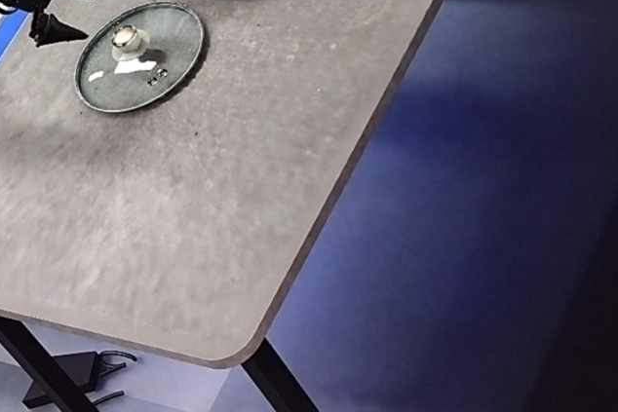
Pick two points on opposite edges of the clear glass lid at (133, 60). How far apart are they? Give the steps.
Real size ≈ 23.5 cm
Endpoints: (79, 97), (199, 17)
Apparent size = √((199 - 79)² + (97 - 17)²) = 144 px
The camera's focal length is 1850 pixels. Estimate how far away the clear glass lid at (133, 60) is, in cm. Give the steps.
Depth = focal length × real size / apparent size = 1850 × 23.5 / 144 = 301.9 cm
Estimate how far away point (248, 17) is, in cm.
300.1
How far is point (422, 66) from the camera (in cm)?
382.7
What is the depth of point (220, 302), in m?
2.622
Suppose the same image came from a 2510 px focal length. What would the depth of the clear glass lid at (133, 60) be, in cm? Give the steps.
Depth = focal length × real size / apparent size = 2510 × 23.5 / 144 = 409.6 cm
